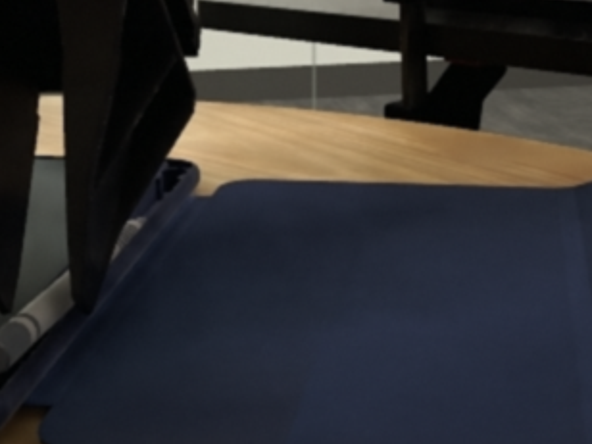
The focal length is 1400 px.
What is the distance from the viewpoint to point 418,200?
1.780ft

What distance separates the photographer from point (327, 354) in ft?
1.294

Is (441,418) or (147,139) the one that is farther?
(147,139)

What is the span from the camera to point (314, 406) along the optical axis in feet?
1.185

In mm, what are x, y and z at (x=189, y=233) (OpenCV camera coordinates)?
(-39, 4, 505)

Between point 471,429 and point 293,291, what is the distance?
0.113 meters

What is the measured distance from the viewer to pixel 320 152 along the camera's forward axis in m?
0.631

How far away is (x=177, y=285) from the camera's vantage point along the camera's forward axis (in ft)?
1.480

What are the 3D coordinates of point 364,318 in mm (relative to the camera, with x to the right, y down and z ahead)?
(20, 29, 421)

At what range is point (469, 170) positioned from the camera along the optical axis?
0.598 m

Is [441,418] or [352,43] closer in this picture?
[441,418]

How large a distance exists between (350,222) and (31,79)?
139 millimetres

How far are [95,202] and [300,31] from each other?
471mm

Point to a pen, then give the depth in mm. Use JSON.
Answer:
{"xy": [27, 320], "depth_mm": 373}

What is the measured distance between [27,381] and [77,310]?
4.8 cm

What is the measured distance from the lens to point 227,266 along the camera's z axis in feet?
1.539

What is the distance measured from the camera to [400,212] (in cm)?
52.8

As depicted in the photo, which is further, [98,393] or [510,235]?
[510,235]
